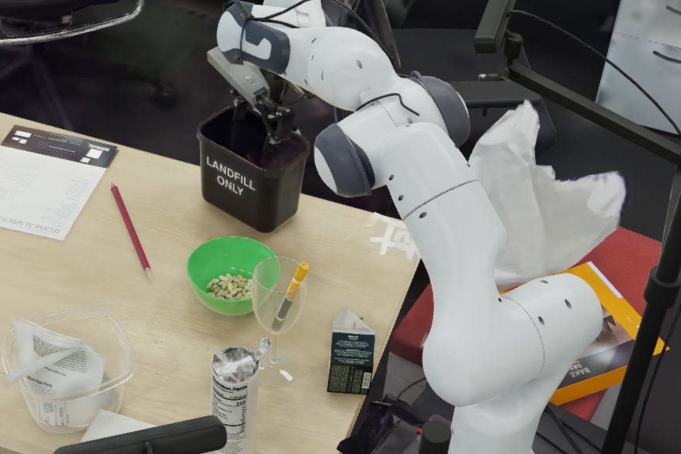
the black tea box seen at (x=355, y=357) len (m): 0.13
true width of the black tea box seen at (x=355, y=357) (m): 0.07
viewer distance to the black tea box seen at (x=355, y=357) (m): 2.14
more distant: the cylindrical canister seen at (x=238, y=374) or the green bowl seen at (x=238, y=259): green bowl
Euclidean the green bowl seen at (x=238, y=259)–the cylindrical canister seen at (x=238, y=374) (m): 0.45
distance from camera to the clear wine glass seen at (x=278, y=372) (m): 2.17
